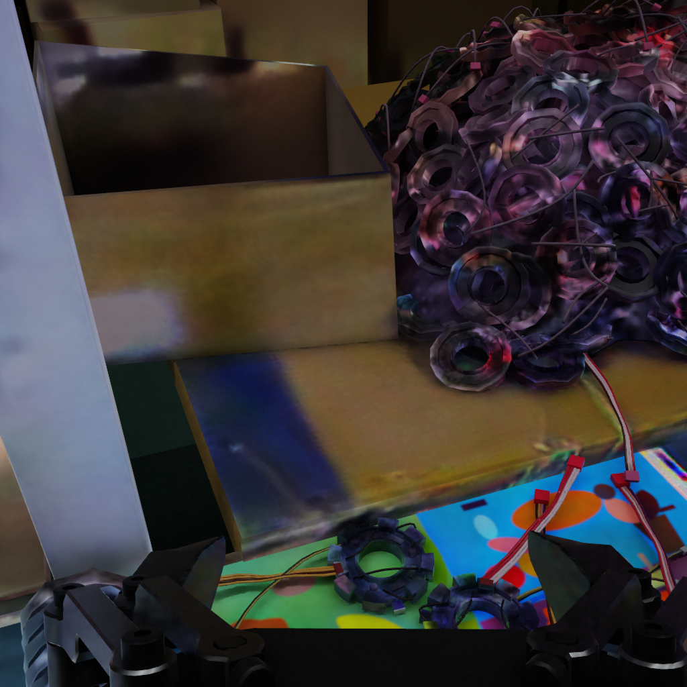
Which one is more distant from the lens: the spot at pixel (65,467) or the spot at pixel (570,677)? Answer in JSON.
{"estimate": "spot at pixel (65,467)"}
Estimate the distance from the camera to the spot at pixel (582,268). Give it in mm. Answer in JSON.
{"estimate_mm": 621}
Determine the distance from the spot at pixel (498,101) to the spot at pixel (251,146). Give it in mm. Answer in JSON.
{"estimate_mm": 292}
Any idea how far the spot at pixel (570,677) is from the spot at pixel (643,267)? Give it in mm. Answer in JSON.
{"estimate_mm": 550}
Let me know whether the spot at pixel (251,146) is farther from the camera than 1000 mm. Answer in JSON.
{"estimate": false}
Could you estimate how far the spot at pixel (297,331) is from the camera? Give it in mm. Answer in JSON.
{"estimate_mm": 623}
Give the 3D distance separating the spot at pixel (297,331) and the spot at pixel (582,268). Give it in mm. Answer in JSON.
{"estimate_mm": 228}
